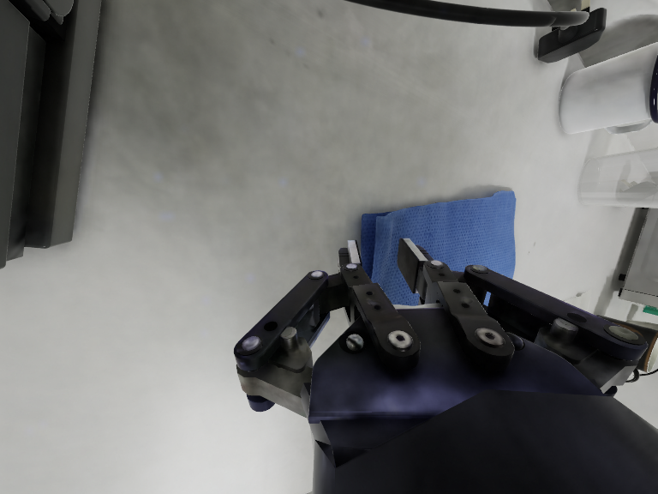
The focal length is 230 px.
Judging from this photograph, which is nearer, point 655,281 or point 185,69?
point 185,69

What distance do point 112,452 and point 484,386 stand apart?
217 mm

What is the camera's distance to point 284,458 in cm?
20.7

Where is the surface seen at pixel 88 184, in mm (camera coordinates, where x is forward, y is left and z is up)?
(121, 126, 32)

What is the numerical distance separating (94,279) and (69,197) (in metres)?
0.045

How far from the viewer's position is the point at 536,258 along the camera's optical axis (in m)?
0.364

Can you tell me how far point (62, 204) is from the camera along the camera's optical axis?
0.344 ft

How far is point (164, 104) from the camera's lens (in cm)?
12.9

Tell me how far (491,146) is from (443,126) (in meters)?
0.084

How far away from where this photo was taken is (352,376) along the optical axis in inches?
2.55

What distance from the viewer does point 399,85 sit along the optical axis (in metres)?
0.197

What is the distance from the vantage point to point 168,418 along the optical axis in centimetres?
15.7

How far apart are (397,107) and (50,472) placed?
34.0 centimetres

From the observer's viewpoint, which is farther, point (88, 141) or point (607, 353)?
point (88, 141)

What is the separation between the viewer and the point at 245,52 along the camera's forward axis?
14.2 cm

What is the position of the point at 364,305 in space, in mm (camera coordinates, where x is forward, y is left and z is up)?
(85, -13, -22)

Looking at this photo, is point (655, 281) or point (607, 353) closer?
point (607, 353)
